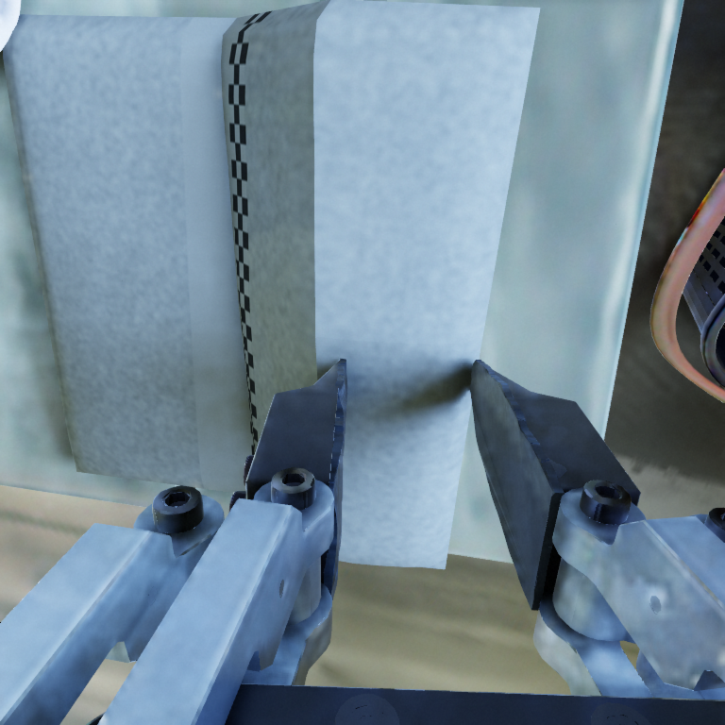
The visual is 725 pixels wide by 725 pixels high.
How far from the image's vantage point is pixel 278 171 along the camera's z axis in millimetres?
123

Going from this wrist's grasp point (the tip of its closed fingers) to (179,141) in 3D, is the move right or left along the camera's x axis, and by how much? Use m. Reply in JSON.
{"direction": "left", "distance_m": 0.058}

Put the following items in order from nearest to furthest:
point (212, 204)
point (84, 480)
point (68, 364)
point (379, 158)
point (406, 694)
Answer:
point (406, 694)
point (379, 158)
point (212, 204)
point (68, 364)
point (84, 480)

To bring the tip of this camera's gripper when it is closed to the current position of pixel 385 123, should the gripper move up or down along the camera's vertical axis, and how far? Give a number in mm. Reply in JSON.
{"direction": "up", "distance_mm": 48}

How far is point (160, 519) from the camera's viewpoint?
6.1 cm

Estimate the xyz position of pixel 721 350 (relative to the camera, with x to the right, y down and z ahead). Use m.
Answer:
(0.253, -0.008, 0.389)

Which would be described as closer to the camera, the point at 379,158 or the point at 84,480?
the point at 379,158

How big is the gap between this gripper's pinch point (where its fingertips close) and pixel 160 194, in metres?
0.081

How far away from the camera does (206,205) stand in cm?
14.6

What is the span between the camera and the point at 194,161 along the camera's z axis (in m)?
0.142

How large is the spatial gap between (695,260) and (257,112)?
29.3cm

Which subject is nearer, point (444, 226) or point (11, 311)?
point (444, 226)

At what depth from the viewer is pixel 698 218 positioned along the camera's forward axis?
31.4cm

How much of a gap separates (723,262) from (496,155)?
46.1 centimetres

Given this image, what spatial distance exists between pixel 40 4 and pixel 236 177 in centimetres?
7.9

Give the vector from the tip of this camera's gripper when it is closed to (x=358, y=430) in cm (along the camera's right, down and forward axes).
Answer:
(-1.2, 1.6, 0.1)

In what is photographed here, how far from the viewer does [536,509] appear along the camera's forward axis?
77 mm

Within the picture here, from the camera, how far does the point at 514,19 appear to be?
0.103m

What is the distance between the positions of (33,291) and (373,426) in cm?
13.5

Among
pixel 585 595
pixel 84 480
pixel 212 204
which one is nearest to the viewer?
pixel 585 595

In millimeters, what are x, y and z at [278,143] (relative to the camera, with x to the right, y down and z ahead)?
(-18, -48, 120)

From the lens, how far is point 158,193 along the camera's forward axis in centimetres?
14.8

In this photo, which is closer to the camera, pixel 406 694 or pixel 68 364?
pixel 406 694

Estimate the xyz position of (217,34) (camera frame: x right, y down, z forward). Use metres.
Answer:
(-0.035, -0.079, 0.132)

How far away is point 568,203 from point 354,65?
2.61 inches

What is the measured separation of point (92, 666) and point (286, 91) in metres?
0.107

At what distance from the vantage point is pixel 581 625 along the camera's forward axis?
0.227 feet
